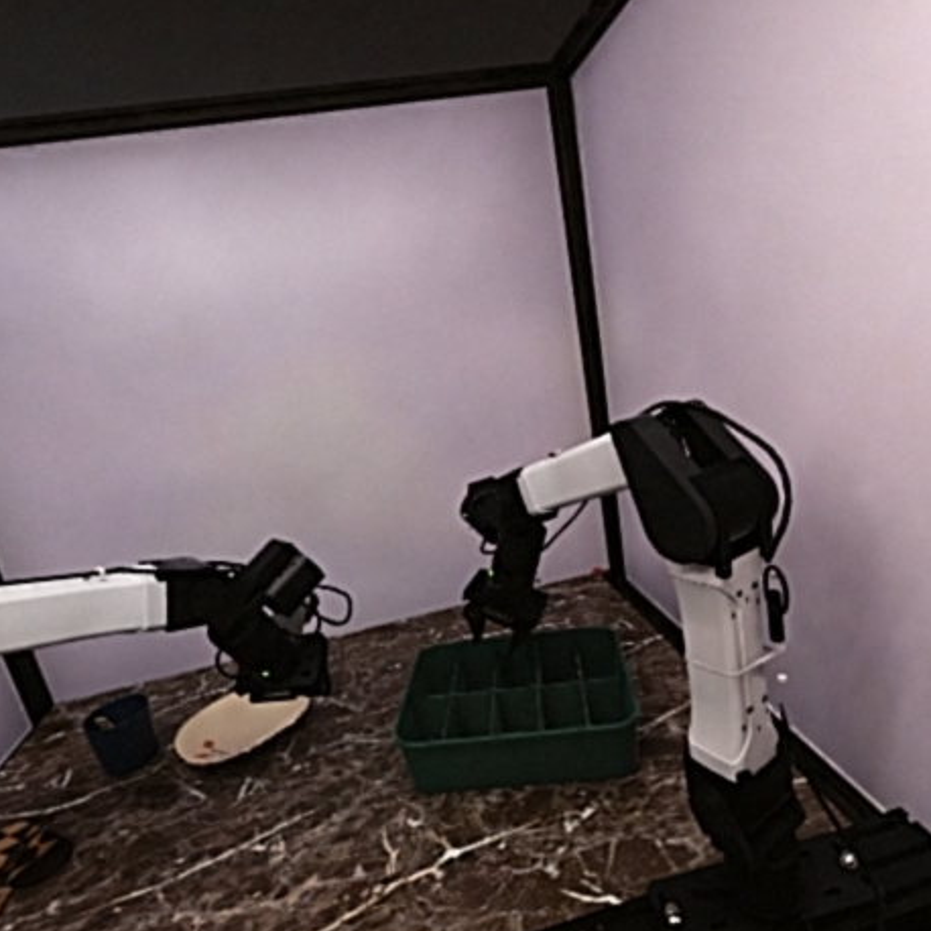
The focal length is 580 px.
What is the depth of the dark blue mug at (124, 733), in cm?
92.8
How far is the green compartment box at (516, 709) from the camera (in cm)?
75.2
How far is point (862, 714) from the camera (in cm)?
63.9
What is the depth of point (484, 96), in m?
1.039
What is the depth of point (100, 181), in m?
0.957
